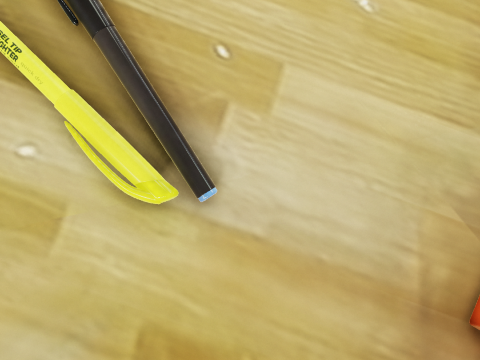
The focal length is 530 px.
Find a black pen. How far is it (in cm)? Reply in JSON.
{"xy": [152, 116], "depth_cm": 22.3}
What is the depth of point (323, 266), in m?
0.23
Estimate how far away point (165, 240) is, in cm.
22.3
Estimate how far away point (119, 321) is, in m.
0.21
